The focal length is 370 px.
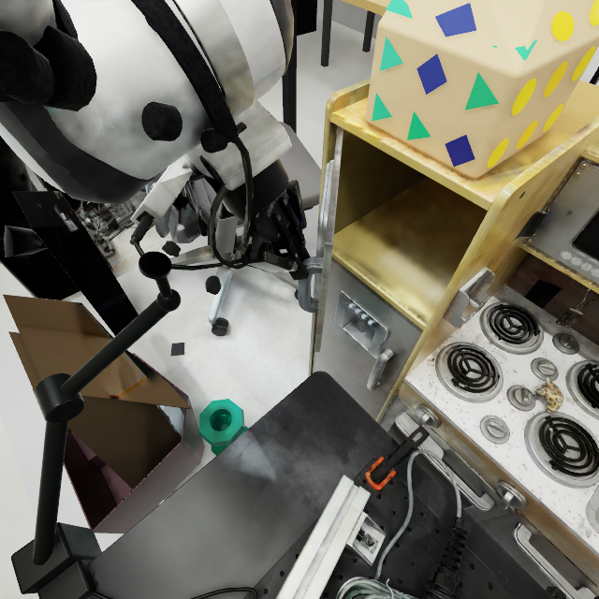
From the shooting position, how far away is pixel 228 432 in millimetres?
1035

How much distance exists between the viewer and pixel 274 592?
0.43m

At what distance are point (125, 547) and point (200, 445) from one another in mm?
724

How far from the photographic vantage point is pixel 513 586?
448mm

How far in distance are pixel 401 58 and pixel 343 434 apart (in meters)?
0.50

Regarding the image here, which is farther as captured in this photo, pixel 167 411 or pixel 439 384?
pixel 167 411

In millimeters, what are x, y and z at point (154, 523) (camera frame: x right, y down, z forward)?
(-190, 294, 482)

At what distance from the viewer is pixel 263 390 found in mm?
1333

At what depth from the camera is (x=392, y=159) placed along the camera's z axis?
71.4 cm

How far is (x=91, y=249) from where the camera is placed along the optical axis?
3.615ft

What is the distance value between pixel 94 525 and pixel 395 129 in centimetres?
105.1

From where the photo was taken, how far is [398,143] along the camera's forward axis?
1.568 ft

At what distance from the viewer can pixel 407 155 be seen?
18.18 inches

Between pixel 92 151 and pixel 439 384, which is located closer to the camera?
pixel 92 151

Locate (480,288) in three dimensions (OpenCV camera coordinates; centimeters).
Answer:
(28.9, -1.7, 58.6)

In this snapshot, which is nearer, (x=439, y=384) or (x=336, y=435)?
(x=336, y=435)

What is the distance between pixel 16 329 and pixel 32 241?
50.0 cm
